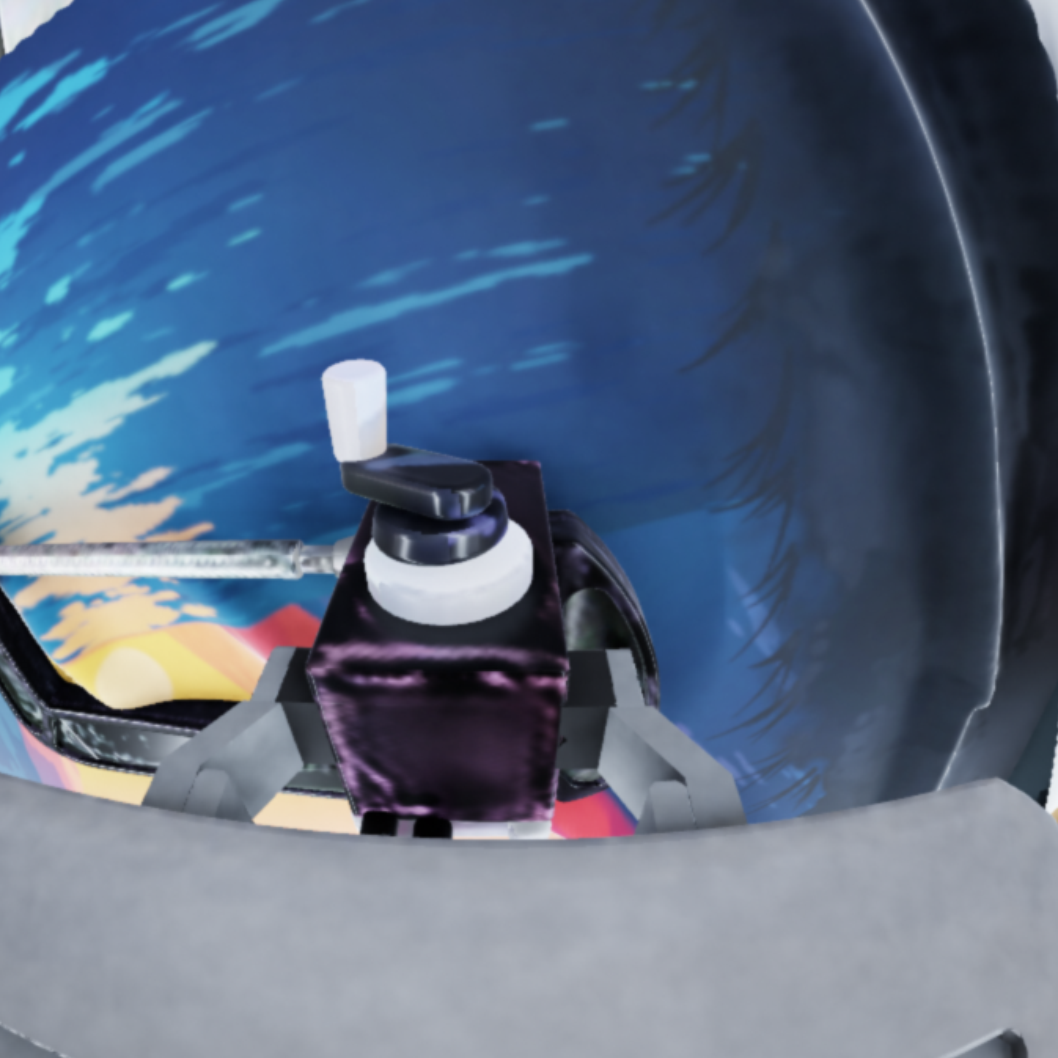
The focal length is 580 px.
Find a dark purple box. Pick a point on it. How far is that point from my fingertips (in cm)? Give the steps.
Where the fingertips would meet: pixel (451, 669), depth ~ 11.7 cm
Dark purple box: pixel (456, 698), depth ~ 9.5 cm
Ahead = object depth - fingertip depth = 9.5 - 11.7 = -2.2 cm
Right of the fingertips ~ 0.3 cm
Down from the fingertips ~ 0.1 cm
Distance = sqrt(ahead**2 + right**2 + down**2) = sqrt((-2.2)**2 + 0.3**2 + 0.1**2) = 2.2 cm
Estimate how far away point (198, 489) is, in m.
0.165
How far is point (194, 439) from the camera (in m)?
0.156
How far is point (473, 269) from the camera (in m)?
0.132
